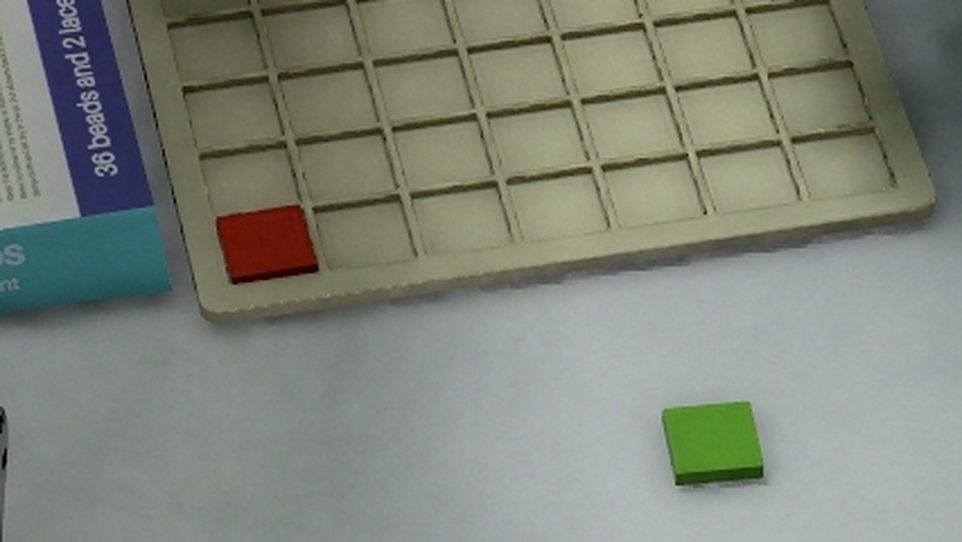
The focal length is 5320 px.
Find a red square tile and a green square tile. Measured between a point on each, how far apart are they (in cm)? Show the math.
Red square tile: pixel (267, 254), depth ≈ 153.1 cm
Green square tile: pixel (692, 448), depth ≈ 149.1 cm
Offset in the image plane ≈ 13.4 cm
Depth offset = 153.1 − 149.1 = 4.0 cm
Straight-line distance = √(offset in the image plane² + depth offset²) = √(13.4² + 4.0²) = 14.0 cm
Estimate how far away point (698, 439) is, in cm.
149.3
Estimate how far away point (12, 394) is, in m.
1.502
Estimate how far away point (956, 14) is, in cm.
162.5
